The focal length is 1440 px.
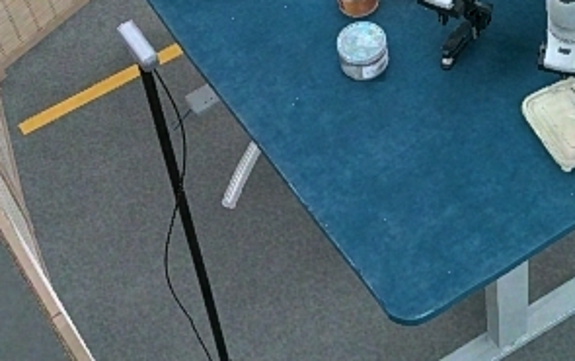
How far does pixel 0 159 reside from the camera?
11.964 feet

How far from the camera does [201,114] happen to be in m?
3.878

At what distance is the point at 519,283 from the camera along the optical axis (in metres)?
3.156

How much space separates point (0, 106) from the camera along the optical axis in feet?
12.879

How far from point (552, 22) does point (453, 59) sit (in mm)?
343

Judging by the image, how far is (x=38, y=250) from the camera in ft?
11.958

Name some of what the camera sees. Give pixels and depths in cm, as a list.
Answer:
- black stand (137, 49): 204.2 cm

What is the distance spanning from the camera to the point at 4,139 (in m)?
3.841

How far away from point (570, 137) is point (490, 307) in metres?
0.586

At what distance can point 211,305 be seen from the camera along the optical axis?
262.5 centimetres

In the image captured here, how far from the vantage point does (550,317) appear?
11.119ft

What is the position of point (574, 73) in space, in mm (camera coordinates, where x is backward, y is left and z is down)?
(-2695, -529, -198)

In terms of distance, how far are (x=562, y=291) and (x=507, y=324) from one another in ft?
0.704

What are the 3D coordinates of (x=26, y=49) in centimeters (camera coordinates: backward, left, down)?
(-405.4, 74.2, -37.2)

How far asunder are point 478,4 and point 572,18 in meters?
0.282
